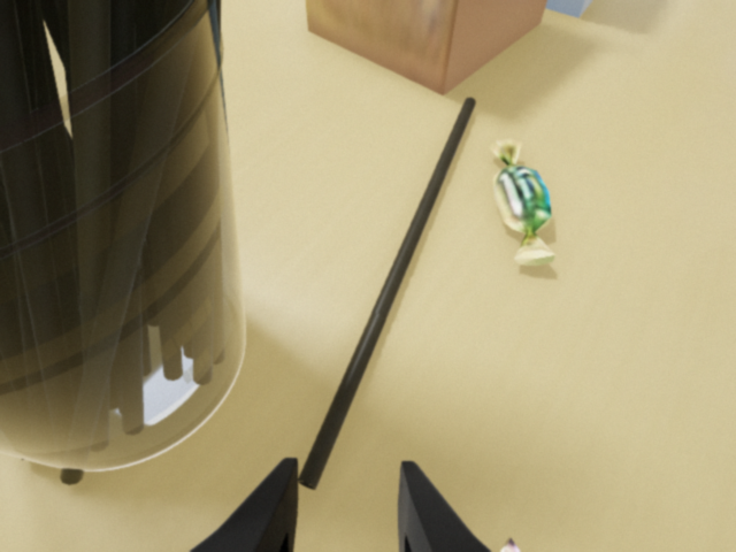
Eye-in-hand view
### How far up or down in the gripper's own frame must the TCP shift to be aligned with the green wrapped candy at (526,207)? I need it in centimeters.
Up: 4.0 cm

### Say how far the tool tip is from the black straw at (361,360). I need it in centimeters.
5.4 cm

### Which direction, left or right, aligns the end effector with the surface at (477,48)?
Right

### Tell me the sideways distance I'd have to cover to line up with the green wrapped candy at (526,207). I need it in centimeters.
Right: 6.8 cm

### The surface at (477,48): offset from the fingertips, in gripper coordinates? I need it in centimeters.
Right: 6.4 cm; up: 10.6 cm; forward: 19.8 cm

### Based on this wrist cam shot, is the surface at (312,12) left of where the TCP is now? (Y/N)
Y

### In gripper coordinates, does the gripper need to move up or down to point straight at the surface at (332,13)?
Up

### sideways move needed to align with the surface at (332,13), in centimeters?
Left: 1.3 cm

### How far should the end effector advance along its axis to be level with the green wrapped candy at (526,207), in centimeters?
10.5 cm

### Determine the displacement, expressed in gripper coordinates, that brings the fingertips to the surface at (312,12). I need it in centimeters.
Left: 2.6 cm; up: 12.8 cm; forward: 23.1 cm

